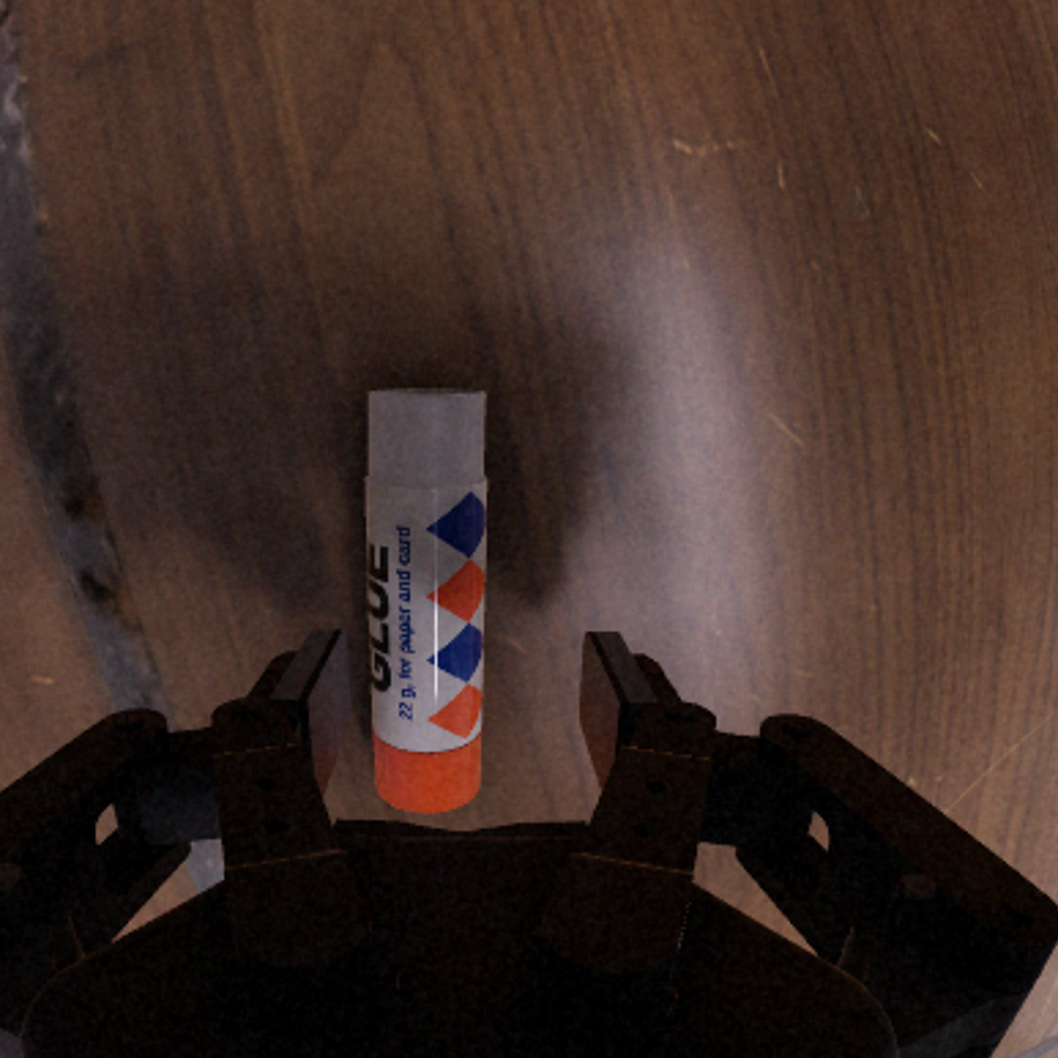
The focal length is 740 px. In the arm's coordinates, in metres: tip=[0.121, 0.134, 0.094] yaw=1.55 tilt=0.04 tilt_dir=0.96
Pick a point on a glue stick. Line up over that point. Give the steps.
Glue stick: at (425, 731)
Going straight down, the gripper lands at: (464, 661)
Gap right in the image ~ -0.009 m
Gap up in the image ~ -0.015 m
Image right, in the arm's axes = (cos(yaw), sin(yaw)) = (cos(1.55), sin(1.55)) = (0.021, 1.000)
Image up, in the arm's axes = (-sin(yaw), cos(yaw)) = (-1.000, 0.021)
Move = gap right * image right + gap up * image up = -0.009 * (0.021, 1.000) + (-0.015) * (-1.000, 0.021) = (0.015, -0.009) m
New position = tip + move = (0.121, 0.134) + (0.015, -0.009) = (0.136, 0.125) m
Length of the move = sqrt(0.015**2 + (-0.009)**2) = 0.017 m
Lined up before the move (within 0.02 m)? 0.017 < 0.02, so yes
